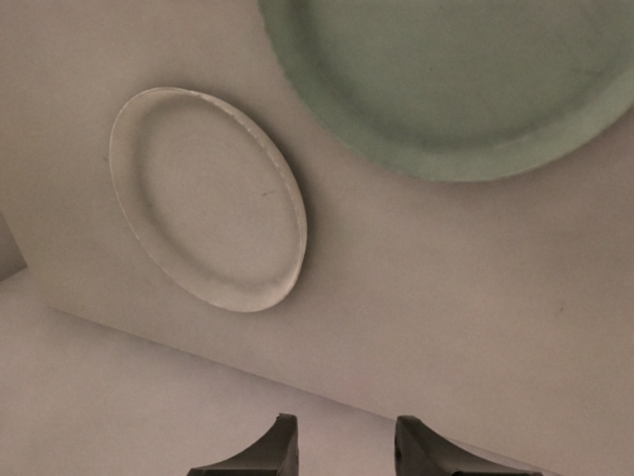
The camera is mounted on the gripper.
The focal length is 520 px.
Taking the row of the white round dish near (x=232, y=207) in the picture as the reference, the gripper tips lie below it.
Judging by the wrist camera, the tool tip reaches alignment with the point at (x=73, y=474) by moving down.
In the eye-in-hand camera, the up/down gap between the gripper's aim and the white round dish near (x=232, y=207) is 7.0 cm up.
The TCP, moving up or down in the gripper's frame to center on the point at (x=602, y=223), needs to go 6.7 cm up.
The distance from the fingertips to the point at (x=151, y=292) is 39.2 cm.
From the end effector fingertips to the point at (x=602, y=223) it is 18.2 cm.
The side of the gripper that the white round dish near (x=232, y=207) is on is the left.
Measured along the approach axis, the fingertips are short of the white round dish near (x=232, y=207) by 22.9 cm.
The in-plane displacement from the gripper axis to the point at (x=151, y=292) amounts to 17.8 cm left and 2.3 cm down.
